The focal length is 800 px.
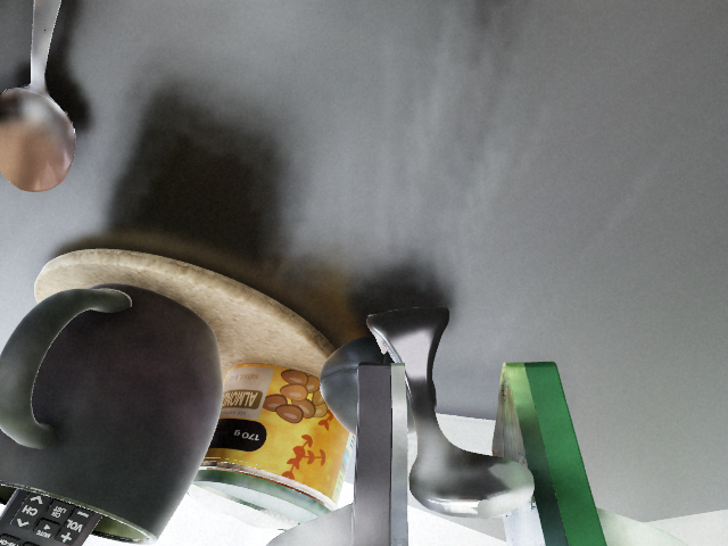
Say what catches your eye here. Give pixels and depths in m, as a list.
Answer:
- black container (99,355): 0.361 m
- spoon (35,141): 0.319 m

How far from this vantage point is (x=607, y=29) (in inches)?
8.24

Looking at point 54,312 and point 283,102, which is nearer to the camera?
point 283,102

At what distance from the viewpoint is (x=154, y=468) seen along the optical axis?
36.0 centimetres

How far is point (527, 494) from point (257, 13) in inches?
7.28

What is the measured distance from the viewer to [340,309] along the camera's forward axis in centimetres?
39.1

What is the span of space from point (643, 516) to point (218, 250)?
35.5 cm

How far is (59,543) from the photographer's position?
39.3 cm

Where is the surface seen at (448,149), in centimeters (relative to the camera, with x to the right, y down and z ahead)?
(2.8, -4.1, 26.7)

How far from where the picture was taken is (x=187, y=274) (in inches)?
15.09

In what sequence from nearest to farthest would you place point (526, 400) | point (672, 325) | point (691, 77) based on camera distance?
1. point (526, 400)
2. point (691, 77)
3. point (672, 325)

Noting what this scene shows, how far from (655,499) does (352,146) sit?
1.152 feet

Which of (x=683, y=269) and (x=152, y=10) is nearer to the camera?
(x=152, y=10)

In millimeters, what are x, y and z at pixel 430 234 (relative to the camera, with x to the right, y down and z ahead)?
(26, -15, 314)

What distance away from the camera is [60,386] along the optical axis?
0.354 metres

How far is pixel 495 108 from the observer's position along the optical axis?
0.245 meters

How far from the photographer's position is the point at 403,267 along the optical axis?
1.118 feet

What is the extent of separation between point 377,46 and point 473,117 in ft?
0.127
